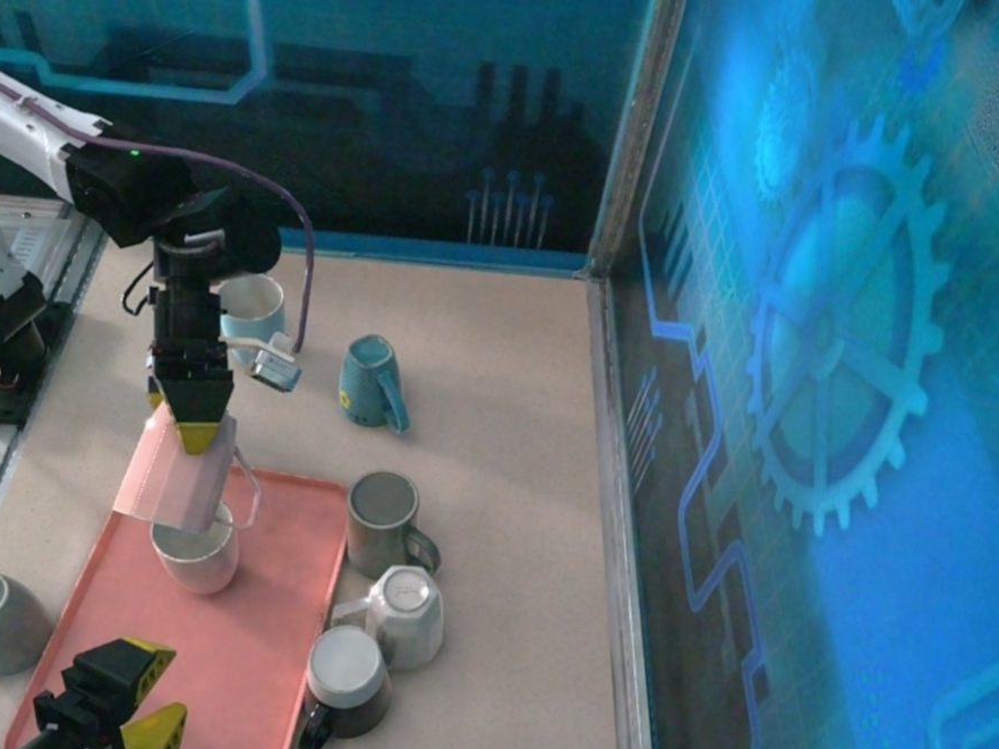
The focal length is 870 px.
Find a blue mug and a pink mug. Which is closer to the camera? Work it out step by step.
Blue mug: at (368, 389), depth ≈ 107.0 cm
Pink mug: at (188, 494), depth ≈ 75.0 cm
Compare the depths: 75.0 < 107.0
Closer: pink mug
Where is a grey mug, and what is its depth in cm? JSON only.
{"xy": [6, 629], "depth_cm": 83.6}
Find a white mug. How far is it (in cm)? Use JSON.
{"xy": [408, 598], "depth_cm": 87.4}
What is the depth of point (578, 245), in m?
1.369
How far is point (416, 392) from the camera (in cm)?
116.8
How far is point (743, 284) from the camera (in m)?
0.790
